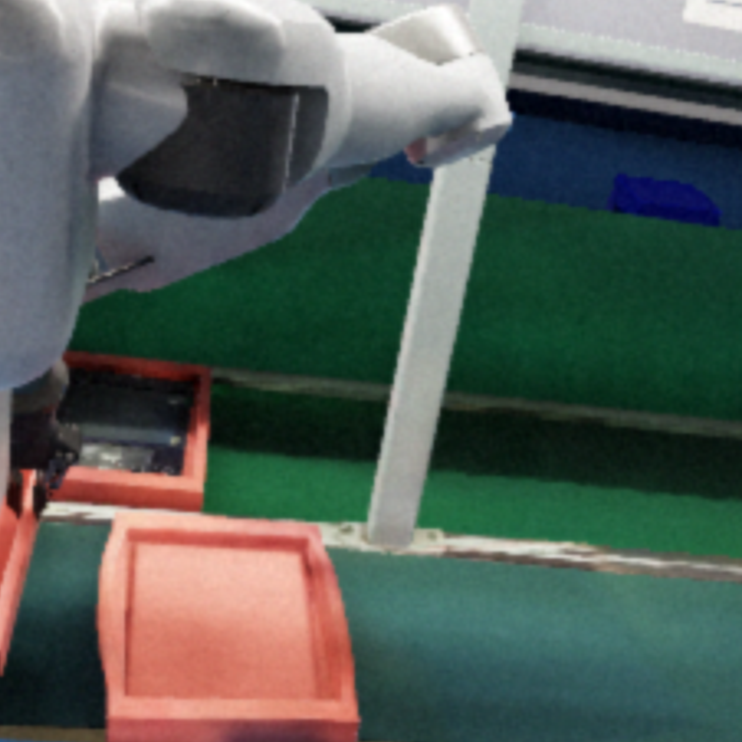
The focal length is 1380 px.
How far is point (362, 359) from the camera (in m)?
1.949
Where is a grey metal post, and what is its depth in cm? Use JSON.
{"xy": [428, 336], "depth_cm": 139.4}
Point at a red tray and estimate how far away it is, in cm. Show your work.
Pixel: (195, 599)
Edge pixels: (98, 628), (347, 628)
Span in the image = 347 - 98 = 249 px
Actual span ≈ 22.7 cm
Depth = focal length * actual span / span in the image = 1380 * 22.7 / 249 = 125.8 cm
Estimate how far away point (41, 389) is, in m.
1.132
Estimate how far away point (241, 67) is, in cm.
73.6
